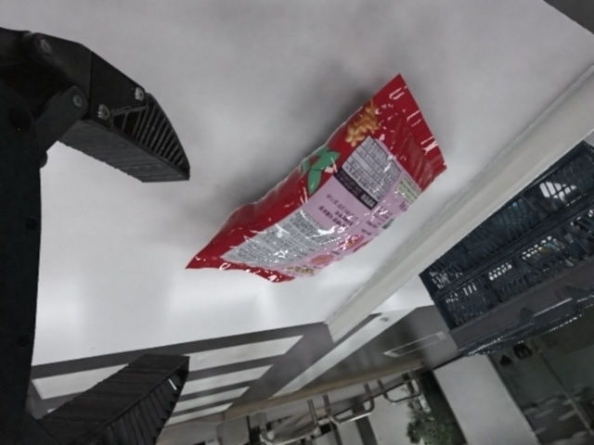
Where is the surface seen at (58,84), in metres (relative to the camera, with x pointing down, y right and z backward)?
(-0.042, -0.073, -0.100)

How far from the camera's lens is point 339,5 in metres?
0.201

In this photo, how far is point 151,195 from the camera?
11.01 inches

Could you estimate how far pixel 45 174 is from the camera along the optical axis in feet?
0.771

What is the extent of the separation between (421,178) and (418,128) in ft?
0.204

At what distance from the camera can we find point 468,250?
0.510 m

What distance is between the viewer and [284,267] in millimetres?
327

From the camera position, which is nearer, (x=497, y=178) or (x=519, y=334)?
(x=497, y=178)

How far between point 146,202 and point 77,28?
0.464 feet

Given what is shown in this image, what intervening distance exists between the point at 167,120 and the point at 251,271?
0.769ft

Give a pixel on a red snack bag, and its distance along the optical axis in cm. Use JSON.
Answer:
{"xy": [326, 219], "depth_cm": 26.6}

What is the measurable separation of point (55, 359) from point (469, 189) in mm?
624

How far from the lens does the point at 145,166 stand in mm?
155

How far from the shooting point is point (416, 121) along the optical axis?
25.6cm

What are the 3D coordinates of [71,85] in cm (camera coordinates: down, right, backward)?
(-4.3, -7.0, -10.3)

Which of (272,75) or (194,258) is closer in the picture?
(272,75)

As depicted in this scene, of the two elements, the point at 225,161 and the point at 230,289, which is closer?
the point at 225,161

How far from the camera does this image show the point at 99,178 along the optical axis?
25.1cm
